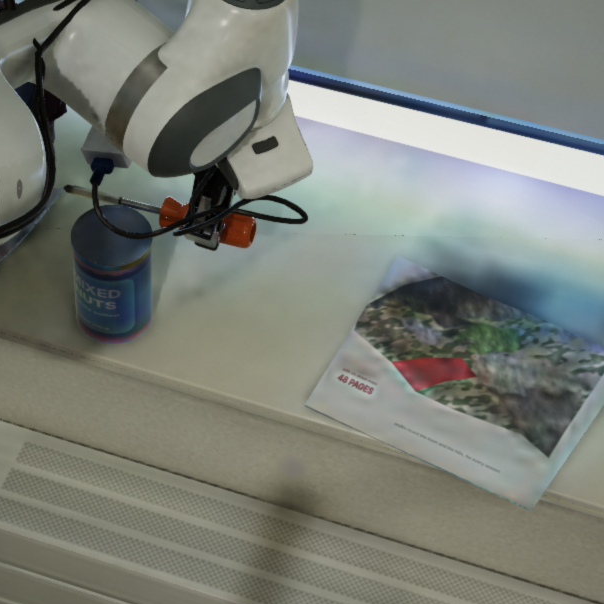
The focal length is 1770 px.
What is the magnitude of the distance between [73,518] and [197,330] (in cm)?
22.8

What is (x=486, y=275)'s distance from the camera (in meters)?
1.740

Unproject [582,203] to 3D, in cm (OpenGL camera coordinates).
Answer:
(28.6, 10.1, -180.7)

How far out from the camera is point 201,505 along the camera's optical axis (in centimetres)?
174.6

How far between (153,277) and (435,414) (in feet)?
1.006

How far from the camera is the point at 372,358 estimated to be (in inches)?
65.52

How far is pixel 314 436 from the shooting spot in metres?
1.654

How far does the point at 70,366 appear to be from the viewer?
1693 mm

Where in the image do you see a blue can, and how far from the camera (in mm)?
[117,267], 1569 mm

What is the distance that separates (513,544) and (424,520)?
3.45 inches

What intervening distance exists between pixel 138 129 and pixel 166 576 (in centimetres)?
55.6

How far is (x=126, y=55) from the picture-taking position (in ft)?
4.258

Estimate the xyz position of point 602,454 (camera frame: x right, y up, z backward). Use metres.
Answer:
(0.274, -0.139, -1.617)

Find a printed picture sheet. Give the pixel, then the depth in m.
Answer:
(474, 405), 1.637 m

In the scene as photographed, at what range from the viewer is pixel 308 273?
68.01 inches

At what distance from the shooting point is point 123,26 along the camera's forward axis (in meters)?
1.308

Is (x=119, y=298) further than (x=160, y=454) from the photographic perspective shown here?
No

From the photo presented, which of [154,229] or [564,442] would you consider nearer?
[564,442]
